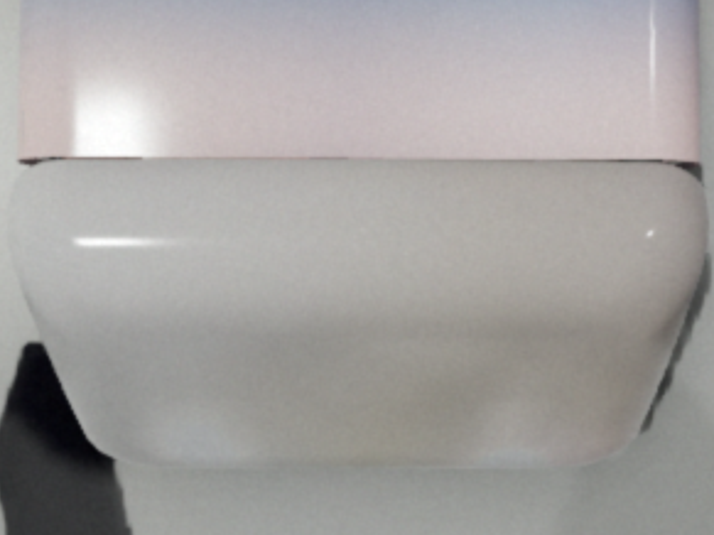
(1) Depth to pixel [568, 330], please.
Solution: 7.8cm
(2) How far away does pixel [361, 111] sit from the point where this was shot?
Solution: 7.8cm
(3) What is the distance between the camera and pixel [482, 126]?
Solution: 7.7cm
